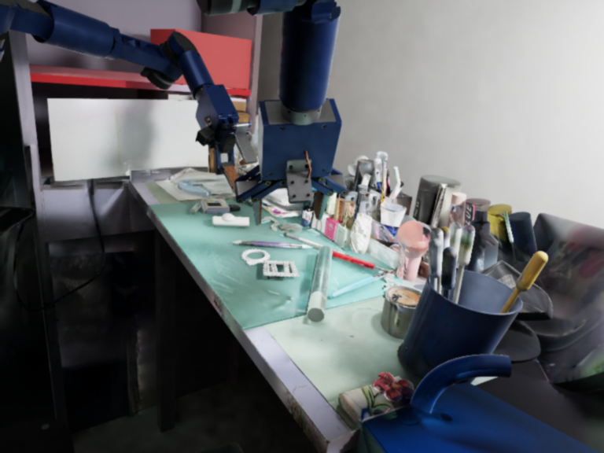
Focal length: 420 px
> Tell me the distance from the viewpoint to the red stylus near column 355, row 259.
Approximately 0.656 m.
> Which is the far one, the floral case near column 399, row 395 or the spot at column 0, row 353?
The spot at column 0, row 353.
> How far away does the pink brush near column 413, row 250 sit from the point where this was shot?
Approximately 0.600 m.
> What's nearer the camera in this picture, the spot at column 576, row 89 or the clear acrylic roller near column 315, row 298?
The clear acrylic roller near column 315, row 298.
> What distance is there between the floral case near column 399, row 395 and the spot at column 0, row 353?
Approximately 1.047 m.
> The spot at column 242, row 215 to the clear acrylic roller near column 315, row 298, how far?
Approximately 0.352 m.
> How far does the camera sit from the spot at column 362, row 392?
Approximately 0.388 m.
> Depth to the spot at column 28, row 442, please.
Approximately 0.726 m.
